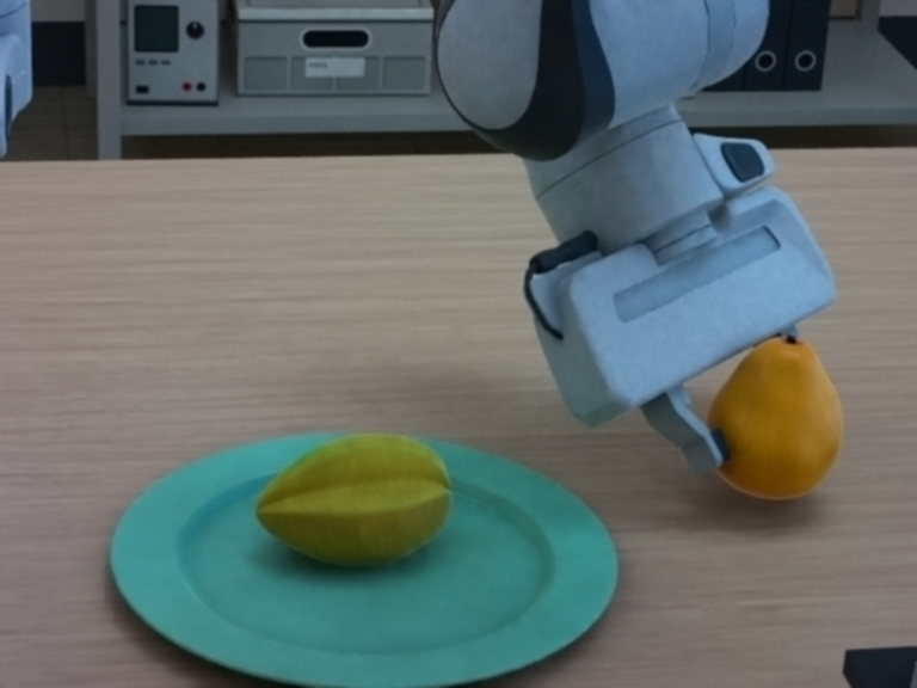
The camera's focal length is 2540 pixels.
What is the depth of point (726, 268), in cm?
134.0
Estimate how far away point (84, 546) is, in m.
1.258
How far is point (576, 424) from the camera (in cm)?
140.6
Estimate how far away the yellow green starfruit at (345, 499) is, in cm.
123.7
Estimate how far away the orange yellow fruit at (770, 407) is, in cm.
129.4
